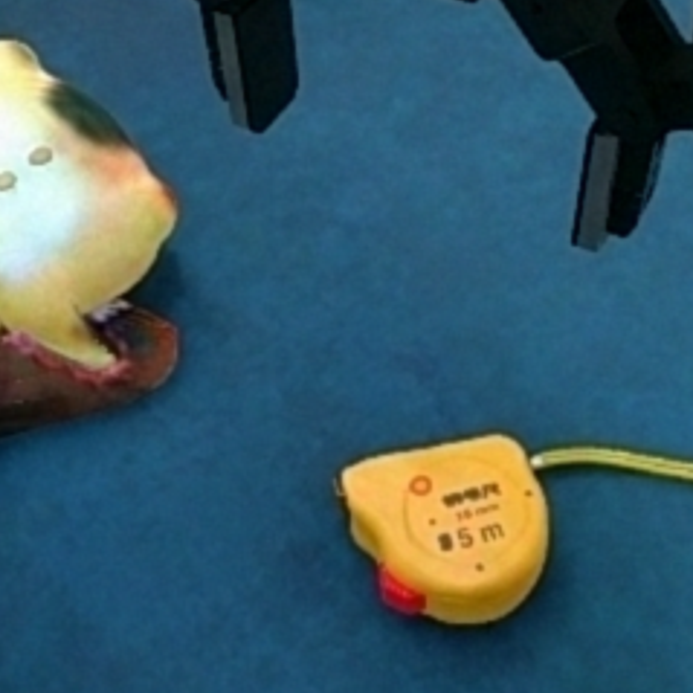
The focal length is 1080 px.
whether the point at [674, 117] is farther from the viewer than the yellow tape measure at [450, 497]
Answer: no
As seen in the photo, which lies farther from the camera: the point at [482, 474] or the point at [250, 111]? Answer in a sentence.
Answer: The farther one is the point at [482, 474].
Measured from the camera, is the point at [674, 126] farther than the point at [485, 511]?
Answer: no
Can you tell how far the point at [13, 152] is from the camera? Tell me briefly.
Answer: Maybe 45.0 centimeters.
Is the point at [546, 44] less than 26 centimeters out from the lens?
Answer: yes
